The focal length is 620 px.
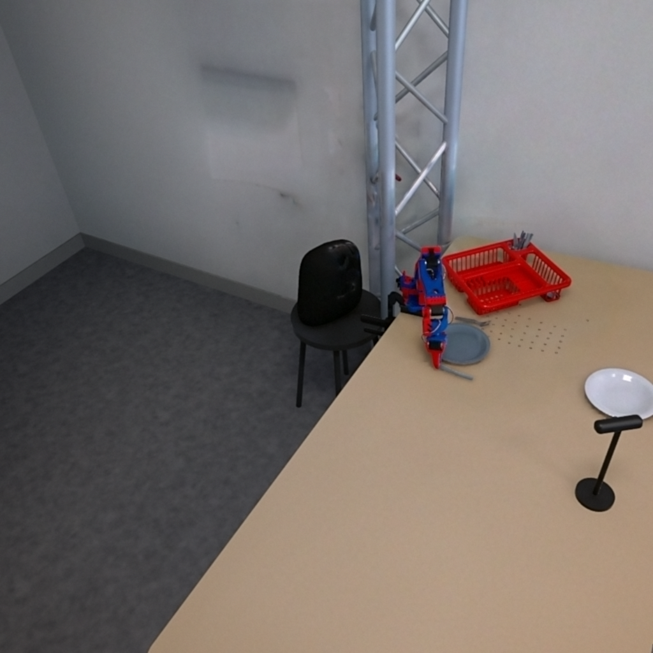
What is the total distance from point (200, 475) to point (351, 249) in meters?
1.043

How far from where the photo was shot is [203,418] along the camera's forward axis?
256.6cm

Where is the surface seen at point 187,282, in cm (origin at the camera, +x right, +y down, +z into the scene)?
(-74.0, -23.6, 330.3)

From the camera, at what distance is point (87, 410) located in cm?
264.4

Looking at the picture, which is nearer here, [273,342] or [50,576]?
[50,576]

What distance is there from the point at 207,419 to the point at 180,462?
8.74 inches

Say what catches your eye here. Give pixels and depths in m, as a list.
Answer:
- black rucksack [320, 268]: 1.996 m
- red dish rack [514, 273]: 1.871 m

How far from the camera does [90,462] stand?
2.433 meters

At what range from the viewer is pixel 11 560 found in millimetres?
2135

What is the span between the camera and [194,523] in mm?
2197

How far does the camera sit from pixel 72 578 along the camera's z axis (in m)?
2.069

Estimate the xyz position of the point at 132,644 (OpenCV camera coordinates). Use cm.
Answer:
(-59.4, 97.2, 189.3)

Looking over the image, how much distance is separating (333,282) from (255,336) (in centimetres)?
99.6

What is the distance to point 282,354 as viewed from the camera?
2824 mm

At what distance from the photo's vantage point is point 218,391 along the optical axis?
8.788ft

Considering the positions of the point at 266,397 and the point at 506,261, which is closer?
the point at 506,261

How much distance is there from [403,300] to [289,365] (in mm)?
1050

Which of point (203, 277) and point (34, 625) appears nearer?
point (34, 625)
